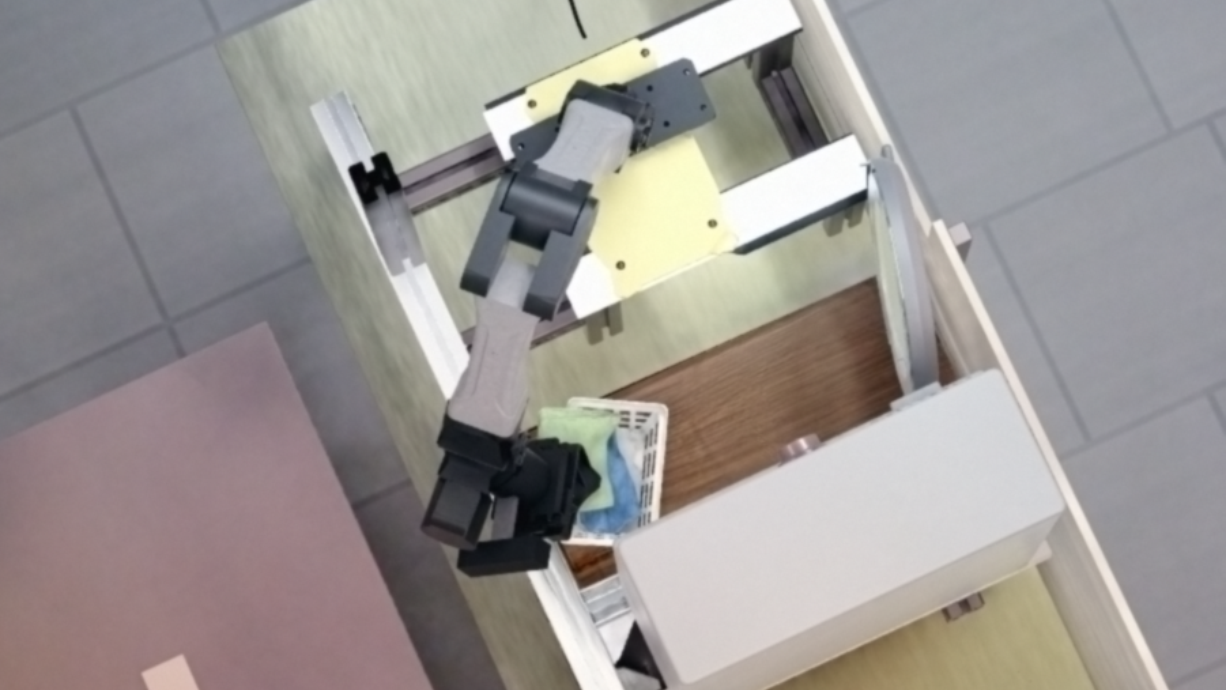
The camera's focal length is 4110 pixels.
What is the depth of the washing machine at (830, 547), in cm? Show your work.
Actual span ≈ 38.9 cm
Endpoints: (642, 635), (1040, 450)
Apparent span = √((1040 - 642)² + (635 - 450)²) = 439 px
Depth = focal length · actual span / apparent span = 4110 · 38.9 / 439 = 364.2 cm
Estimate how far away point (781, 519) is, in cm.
363.9
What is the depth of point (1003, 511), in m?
3.632
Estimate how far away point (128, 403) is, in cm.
429.9
